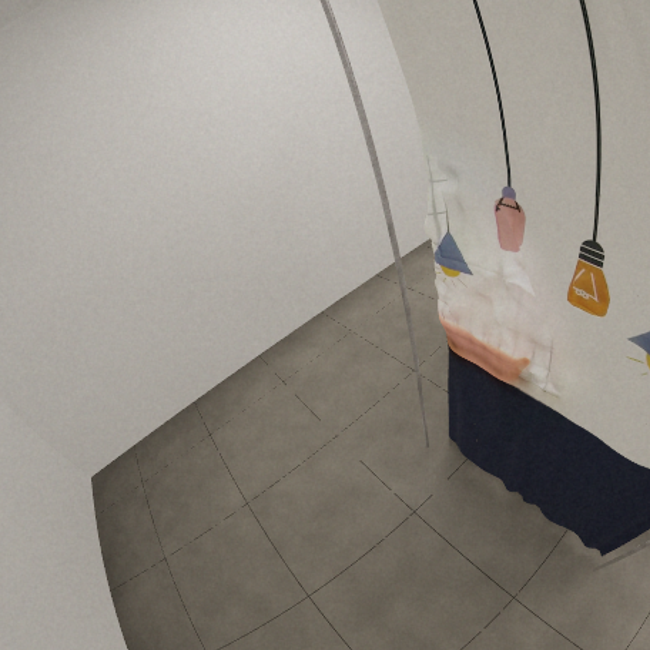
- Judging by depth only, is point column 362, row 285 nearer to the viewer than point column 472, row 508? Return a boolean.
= False
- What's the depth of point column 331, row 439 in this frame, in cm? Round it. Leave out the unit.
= 170
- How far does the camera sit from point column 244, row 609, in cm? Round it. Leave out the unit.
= 107
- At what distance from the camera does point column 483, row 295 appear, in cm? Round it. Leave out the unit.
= 78
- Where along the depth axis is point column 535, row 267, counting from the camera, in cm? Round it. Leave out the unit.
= 60
